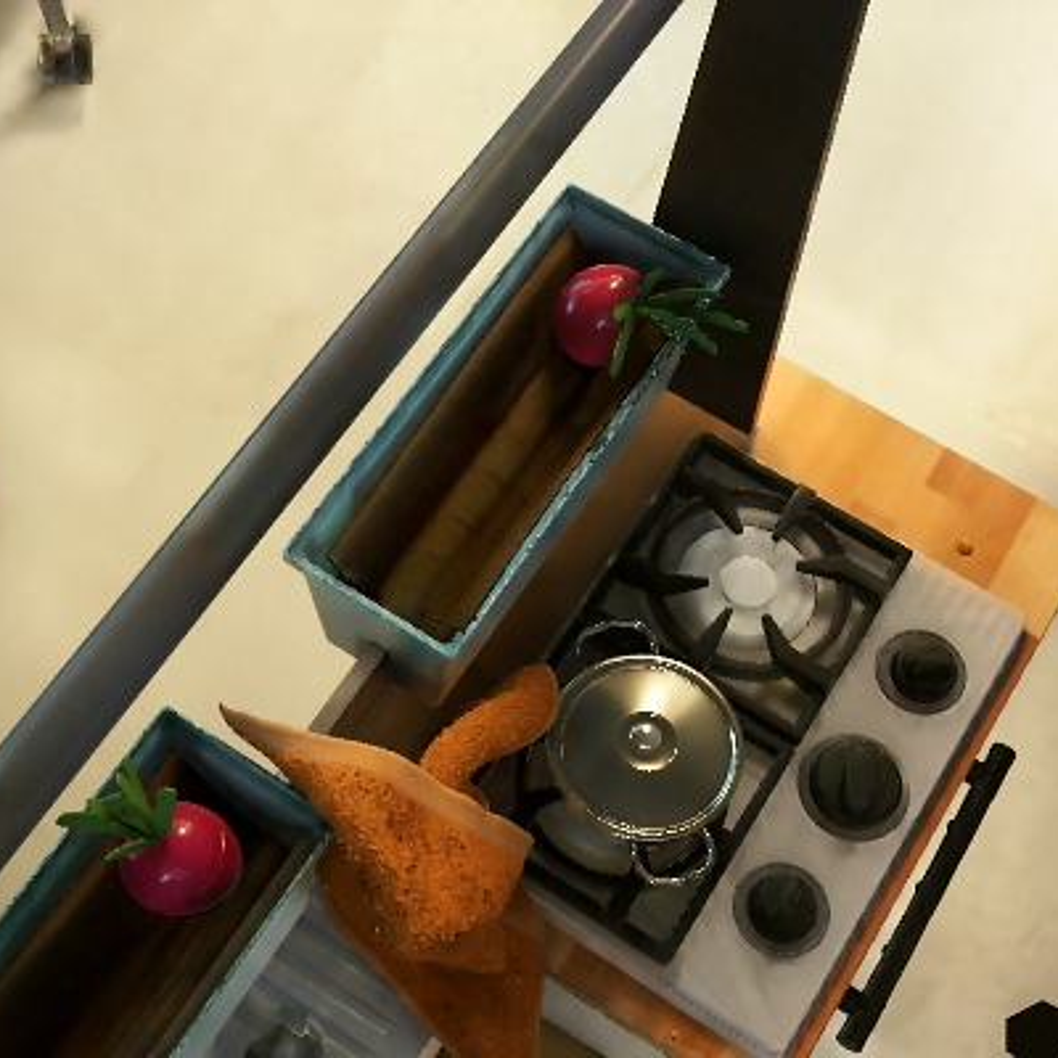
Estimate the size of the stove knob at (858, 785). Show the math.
Physical size ≈ 4.9 cm
Opposite edges: (809, 785), (901, 785)
Size in pixels = 901 - 809 = 92 px
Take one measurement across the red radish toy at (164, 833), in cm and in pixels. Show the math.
Physical size ≈ 4.5 cm
Opposite edges: (122, 878), (193, 804)
Size in pixels = √((193 - 122)² + (878 - 804)²) = 103 px
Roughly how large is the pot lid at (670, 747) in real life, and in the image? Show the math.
Physical size ≈ 9.9 cm
Opposite edges: (548, 747), (743, 747)
Size in pixels = 743 - 548 = 195 px
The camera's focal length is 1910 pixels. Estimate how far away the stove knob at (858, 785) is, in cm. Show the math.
Depth = focal length · physical size / size in pixels = 1910 · 4.9 / 92 = 101.7 cm
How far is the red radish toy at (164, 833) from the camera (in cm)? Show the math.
Depth = focal length · physical size / size in pixels = 1910 · 4.5 / 103 = 83.4 cm
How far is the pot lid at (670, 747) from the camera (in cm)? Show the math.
Depth = focal length · physical size / size in pixels = 1910 · 9.9 / 195 = 97.0 cm
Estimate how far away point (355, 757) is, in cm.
83.6
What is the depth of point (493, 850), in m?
0.885
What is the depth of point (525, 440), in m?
0.994
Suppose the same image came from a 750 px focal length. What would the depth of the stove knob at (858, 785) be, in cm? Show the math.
Depth = focal length · physical size / size in pixels = 750 · 4.9 / 92 = 39.9 cm
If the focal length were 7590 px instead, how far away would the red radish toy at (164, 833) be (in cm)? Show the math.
Depth = focal length · physical size / size in pixels = 7590 · 4.5 / 103 = 331.6 cm
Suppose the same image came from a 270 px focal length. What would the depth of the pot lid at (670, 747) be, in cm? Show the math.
Depth = focal length · physical size / size in pixels = 270 · 9.9 / 195 = 13.7 cm
